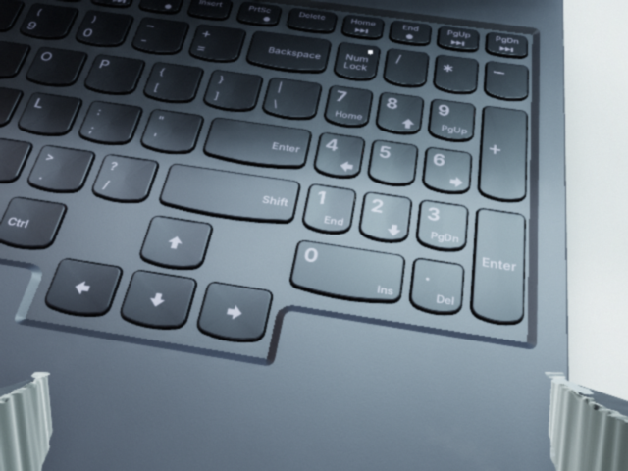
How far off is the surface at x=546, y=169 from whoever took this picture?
Approx. 19.2 centimetres.
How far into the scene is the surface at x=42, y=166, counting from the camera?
Approx. 19.2 centimetres.
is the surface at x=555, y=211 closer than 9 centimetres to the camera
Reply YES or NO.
NO.
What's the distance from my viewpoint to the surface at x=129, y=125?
Approx. 20.0 centimetres.
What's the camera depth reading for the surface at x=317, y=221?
Approx. 18.4 centimetres.
